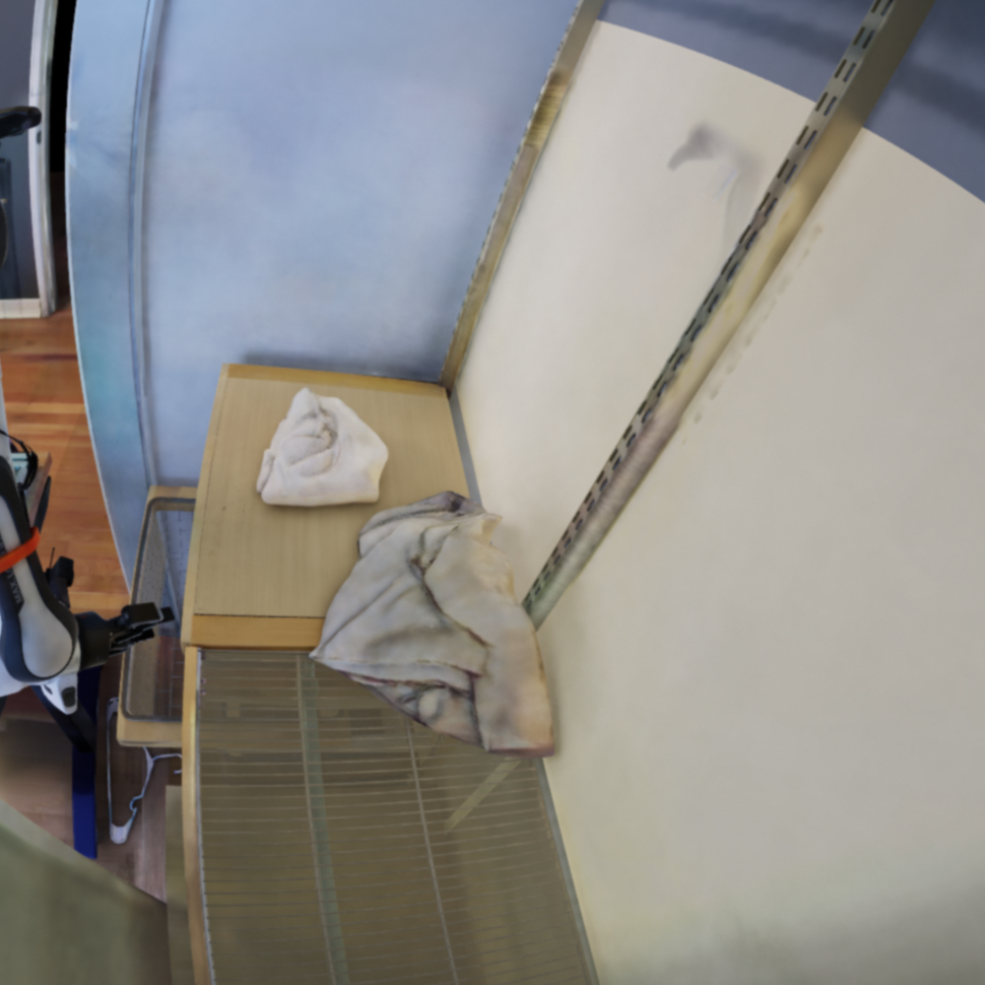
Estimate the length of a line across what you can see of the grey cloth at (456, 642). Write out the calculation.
True span ~ 25.2 cm
Endpoints: (422, 724), (497, 548)
Span in pixels = sqrt((497 - 422)**2 + (724 - 548)**2) = 191 px
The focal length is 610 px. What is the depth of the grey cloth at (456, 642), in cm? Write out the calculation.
Depth = focal length * true span / span in pixels = 610 * 25.2 / 191 = 80.5 cm
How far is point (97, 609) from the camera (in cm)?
163.1
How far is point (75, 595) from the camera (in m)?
1.62
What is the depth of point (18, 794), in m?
1.20
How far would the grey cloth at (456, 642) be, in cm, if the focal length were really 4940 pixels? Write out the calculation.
Depth = focal length * true span / span in pixels = 4940 * 25.2 / 191 = 651.8 cm
